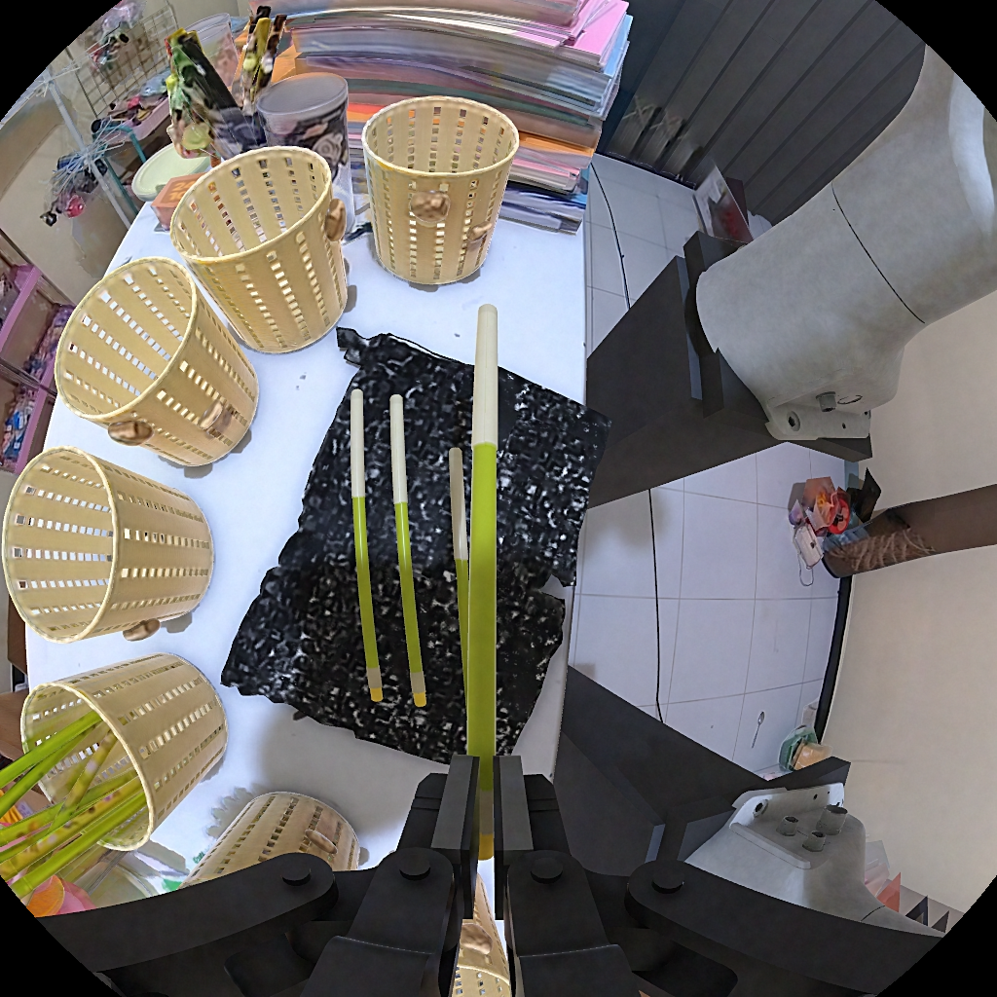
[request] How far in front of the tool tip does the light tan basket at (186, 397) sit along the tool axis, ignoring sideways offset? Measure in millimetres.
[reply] 62 millimetres
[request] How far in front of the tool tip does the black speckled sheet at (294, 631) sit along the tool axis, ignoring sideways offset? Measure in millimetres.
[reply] 127 millimetres
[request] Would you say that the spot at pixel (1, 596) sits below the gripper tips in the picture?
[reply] no
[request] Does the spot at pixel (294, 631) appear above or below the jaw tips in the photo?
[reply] above
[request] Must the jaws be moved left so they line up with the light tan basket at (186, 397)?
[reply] yes
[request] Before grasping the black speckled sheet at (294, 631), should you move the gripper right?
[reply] no
